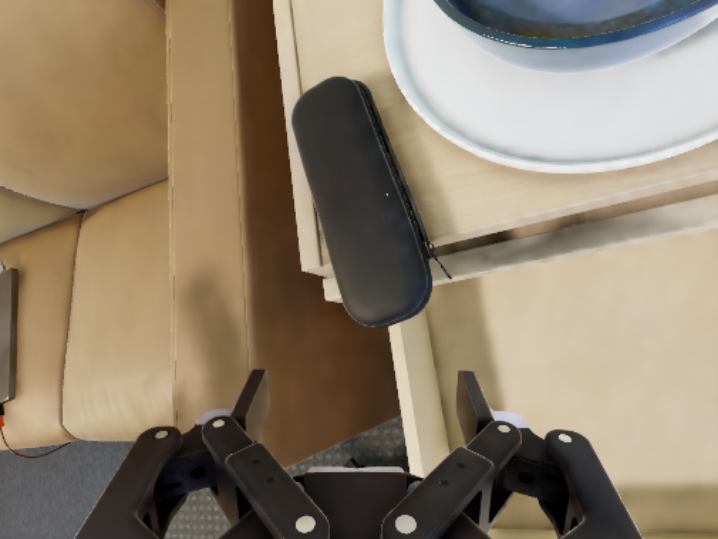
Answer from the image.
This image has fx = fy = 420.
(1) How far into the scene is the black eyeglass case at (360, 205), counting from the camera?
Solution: ~0.265 metres.
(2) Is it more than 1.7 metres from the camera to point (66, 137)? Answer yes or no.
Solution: No.
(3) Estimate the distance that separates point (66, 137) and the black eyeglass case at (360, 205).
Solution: ~0.688 metres.
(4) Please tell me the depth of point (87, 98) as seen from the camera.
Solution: ~0.629 metres.
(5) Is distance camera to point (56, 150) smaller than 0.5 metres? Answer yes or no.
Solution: No.
